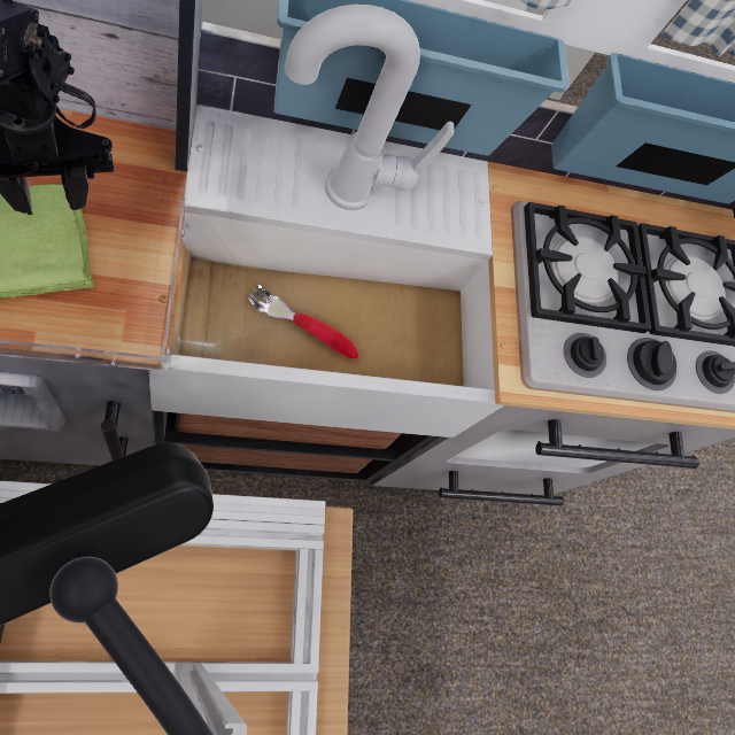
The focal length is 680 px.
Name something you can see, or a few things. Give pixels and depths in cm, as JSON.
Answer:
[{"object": "knob", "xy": [647, 356], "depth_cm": 70.8}, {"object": "tap lever", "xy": [407, 172], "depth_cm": 66.4}, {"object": "tap spout", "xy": [324, 25], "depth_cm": 49.0}, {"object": "red handled fork", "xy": [329, 337], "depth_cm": 74.3}]

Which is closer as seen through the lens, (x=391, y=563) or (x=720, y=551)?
(x=391, y=563)

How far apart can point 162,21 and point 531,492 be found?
2.957 feet

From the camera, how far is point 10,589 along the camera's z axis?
19.7cm

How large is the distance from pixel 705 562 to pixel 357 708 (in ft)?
2.334

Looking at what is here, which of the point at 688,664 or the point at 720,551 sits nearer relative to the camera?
the point at 688,664

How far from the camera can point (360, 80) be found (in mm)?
599

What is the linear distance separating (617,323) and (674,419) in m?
0.119

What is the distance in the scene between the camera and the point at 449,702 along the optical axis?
1.077m

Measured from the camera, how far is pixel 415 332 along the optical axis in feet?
2.553

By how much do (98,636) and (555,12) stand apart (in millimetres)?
591

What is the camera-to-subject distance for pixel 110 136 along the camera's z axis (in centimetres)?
65.4

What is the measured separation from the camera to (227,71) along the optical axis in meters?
0.651

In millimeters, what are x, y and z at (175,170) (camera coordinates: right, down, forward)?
(-186, -190, 660)

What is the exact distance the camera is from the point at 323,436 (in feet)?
3.045

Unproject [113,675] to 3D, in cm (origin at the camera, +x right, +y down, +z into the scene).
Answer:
(-18.7, 22.7, 50.4)

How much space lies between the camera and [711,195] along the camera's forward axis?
76.5 centimetres

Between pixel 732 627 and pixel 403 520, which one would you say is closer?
pixel 403 520
